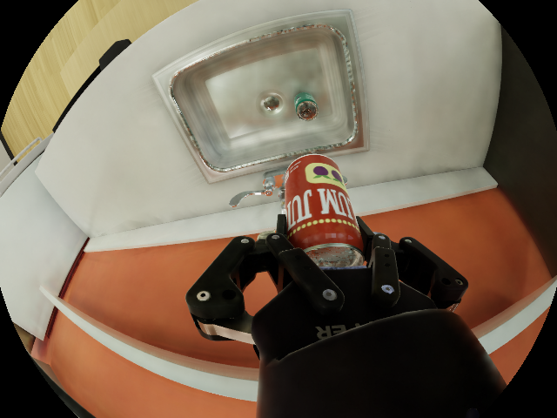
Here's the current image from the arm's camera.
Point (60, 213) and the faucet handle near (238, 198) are 128.7 centimeters apart.
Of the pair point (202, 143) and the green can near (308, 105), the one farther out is point (202, 143).
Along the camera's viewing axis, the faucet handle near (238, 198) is 51.5 centimeters out.
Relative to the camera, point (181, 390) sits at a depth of 29.0 centimeters.
